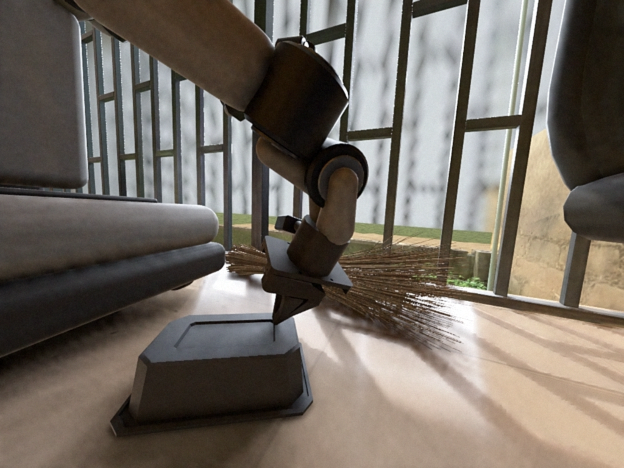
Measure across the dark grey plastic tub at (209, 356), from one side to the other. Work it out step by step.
Physical size ≈ 12.2 cm
Opposite edges: (200, 315), (213, 425)
Size in the image = √((213 − 200)² + (425 − 315)²) = 111 px
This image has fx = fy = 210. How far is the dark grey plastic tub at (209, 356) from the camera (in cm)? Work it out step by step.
Depth = focal length × physical size ÷ size in the image = 210 × 12.2 ÷ 111 = 23.1 cm
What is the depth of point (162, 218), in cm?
34.7
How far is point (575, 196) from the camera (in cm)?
8.6
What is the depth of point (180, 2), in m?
0.121
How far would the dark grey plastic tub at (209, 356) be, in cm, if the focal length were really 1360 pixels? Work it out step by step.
Depth = focal length × physical size ÷ size in the image = 1360 × 12.2 ÷ 111 = 149.5 cm
